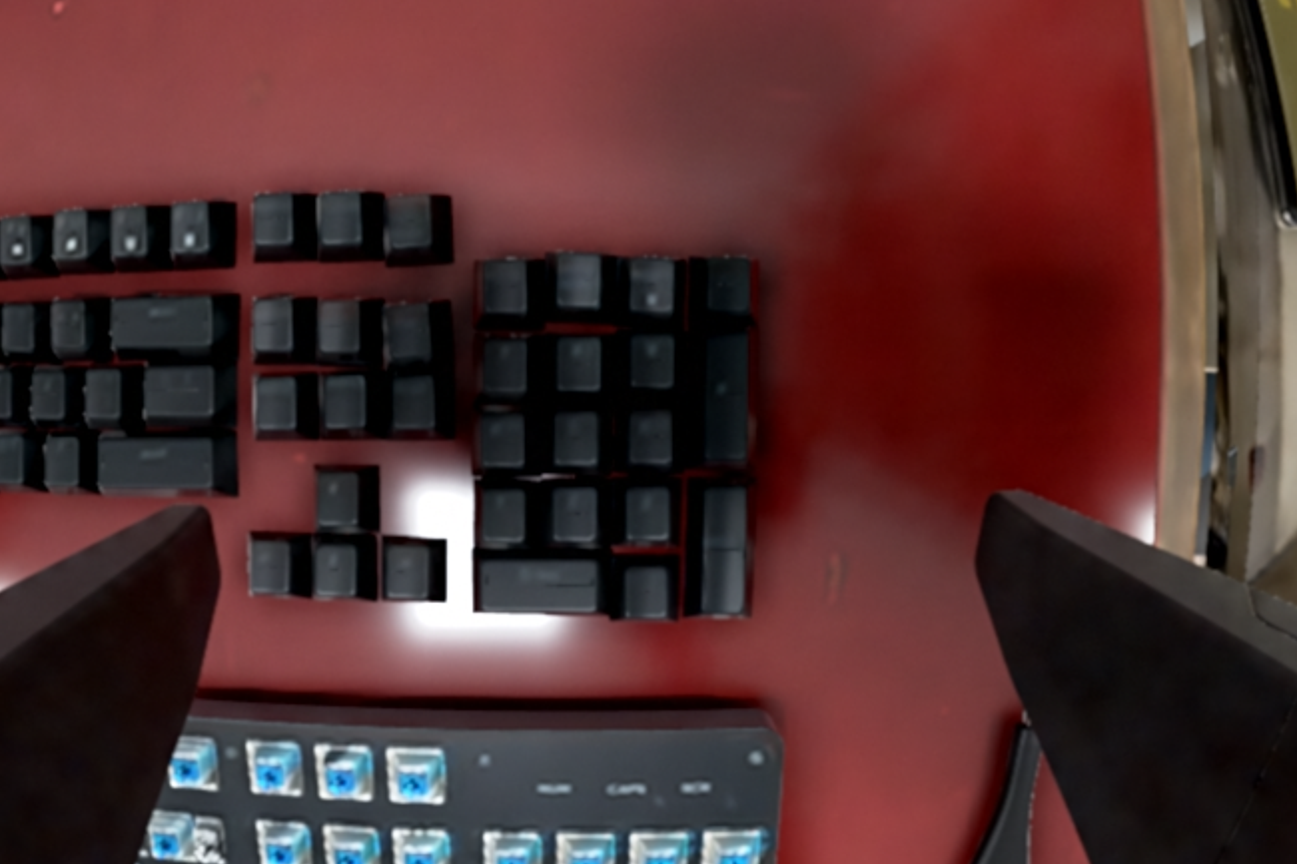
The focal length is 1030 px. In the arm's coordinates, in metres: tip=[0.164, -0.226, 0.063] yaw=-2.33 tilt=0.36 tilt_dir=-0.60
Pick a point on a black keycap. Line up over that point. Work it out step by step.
Black keycap: pixel (587, 278)
Where the gripper would land: (604, 445)
Gap right in the picture ≈ -0.003 m
Gap up in the picture ≈ 0.041 m
Picture right, in the arm's axes = (cos(yaw), sin(yaw)) = (cos(-2.33), sin(-2.33)) = (-0.688, -0.725)
Picture up, in the arm's axes = (-sin(yaw), cos(yaw)) = (0.725, -0.688)
Move = gap right × picture right + gap up × picture up = -0.003 × (-0.688, -0.725) + 0.041 × (0.725, -0.688) = (0.032, -0.026) m
Target = tip + move = (0.164, -0.226) + (0.032, -0.026) = (0.196, -0.252) m
Length of the move = √(0.032² + (-0.026)²) = 0.041 m
Already lined up (within 0.02 m)? 0.041 ≥ 0.02, so no
